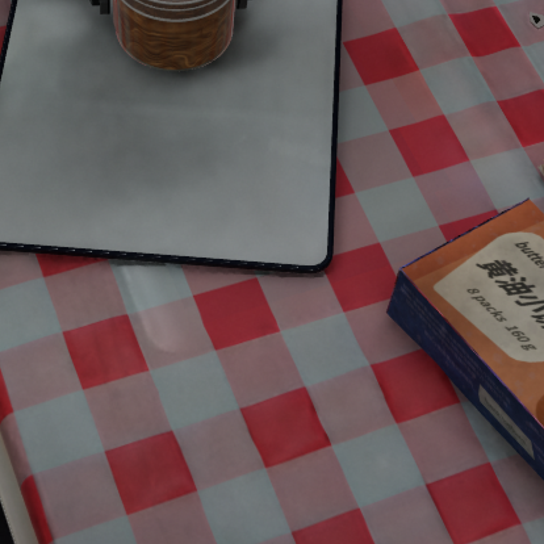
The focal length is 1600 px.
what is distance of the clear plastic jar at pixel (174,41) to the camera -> 1046 mm.
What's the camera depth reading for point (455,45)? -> 1105 mm.
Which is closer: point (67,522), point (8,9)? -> Point (67,522).
